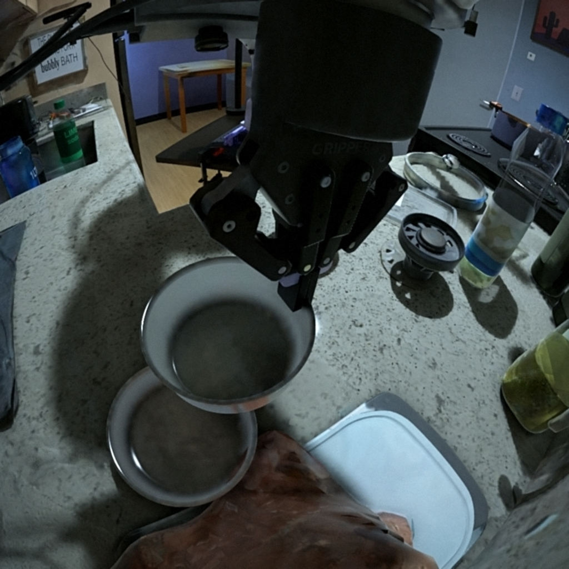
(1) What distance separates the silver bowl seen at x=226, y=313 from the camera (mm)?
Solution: 230
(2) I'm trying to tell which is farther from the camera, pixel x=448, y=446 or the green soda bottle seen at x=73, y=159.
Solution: green soda bottle seen at x=73, y=159
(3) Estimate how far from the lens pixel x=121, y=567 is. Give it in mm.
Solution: 124
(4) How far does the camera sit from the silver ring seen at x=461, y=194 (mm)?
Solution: 524
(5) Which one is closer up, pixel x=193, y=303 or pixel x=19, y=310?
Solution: pixel x=193, y=303
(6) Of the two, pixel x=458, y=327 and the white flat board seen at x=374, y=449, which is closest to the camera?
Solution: white flat board seen at x=374, y=449
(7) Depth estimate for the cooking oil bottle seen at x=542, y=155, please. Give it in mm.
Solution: 223
